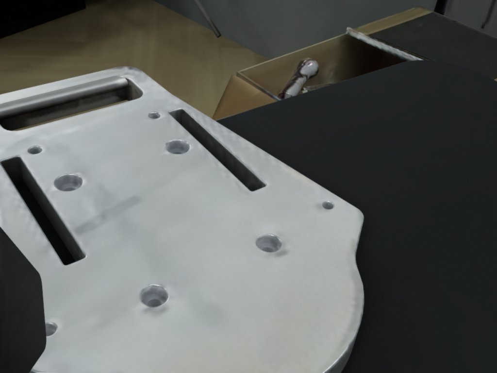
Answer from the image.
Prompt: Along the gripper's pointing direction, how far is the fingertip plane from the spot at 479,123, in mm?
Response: 383 mm

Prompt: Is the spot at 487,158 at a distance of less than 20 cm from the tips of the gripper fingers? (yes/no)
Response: no

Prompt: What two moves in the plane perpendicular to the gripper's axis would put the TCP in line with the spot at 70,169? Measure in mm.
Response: left 110 mm, down 28 mm

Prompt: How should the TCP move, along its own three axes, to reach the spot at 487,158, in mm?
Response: right 166 mm, down 36 mm, forward 340 mm

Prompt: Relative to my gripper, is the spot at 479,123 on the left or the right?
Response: right

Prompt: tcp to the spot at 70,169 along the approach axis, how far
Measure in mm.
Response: 257 mm

